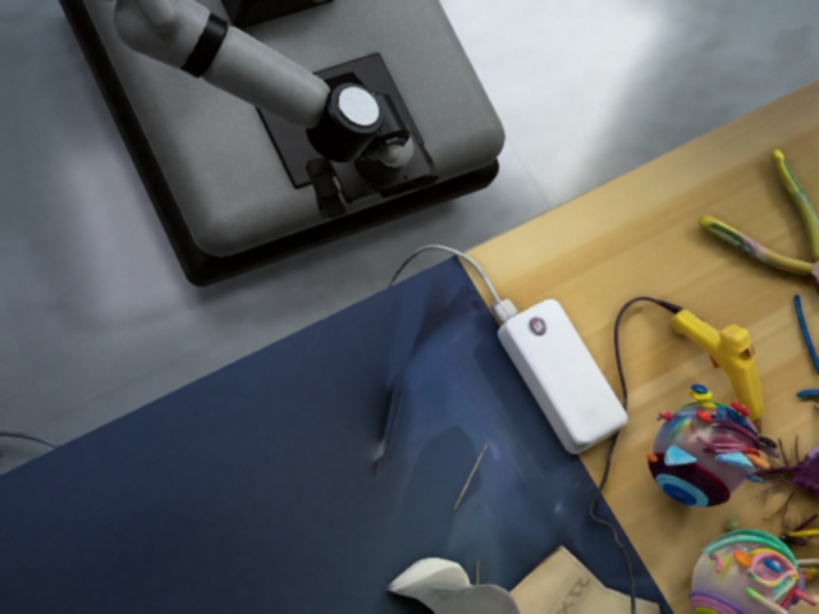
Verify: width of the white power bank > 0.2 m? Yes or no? no
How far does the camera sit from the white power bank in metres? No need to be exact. ~1.9 m
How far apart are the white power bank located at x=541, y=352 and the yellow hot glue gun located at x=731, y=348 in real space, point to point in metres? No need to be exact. ~0.2 m
